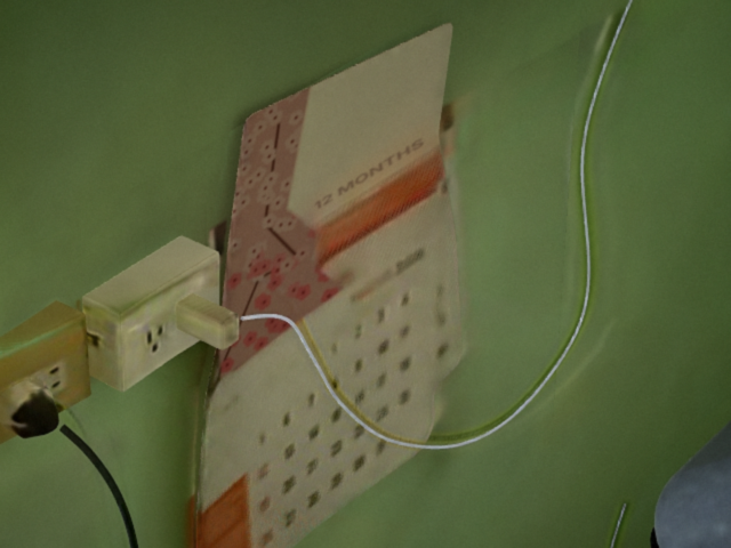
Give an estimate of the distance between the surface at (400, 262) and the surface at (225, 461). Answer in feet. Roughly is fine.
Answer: 1 ft.
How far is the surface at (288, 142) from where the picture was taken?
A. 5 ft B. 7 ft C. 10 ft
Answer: B.
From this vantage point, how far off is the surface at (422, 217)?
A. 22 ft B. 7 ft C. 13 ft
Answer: B.
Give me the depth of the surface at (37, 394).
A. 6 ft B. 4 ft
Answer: A.
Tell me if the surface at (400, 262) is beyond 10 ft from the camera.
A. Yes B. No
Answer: B.
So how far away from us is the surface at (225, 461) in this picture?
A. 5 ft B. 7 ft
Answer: B.
